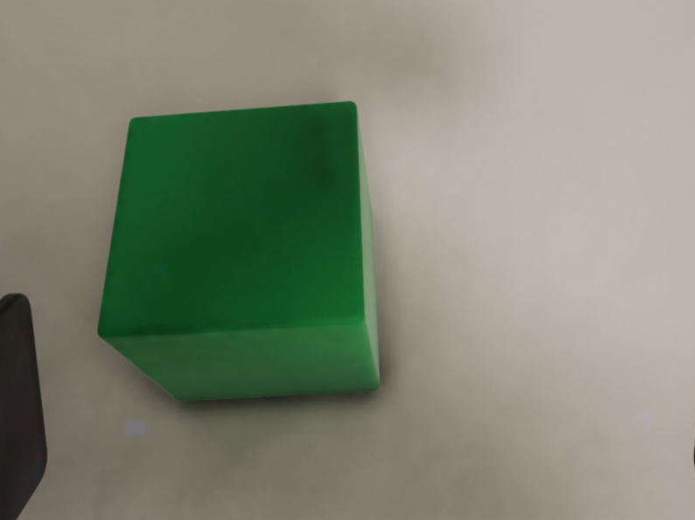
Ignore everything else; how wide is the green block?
5.2 centimeters

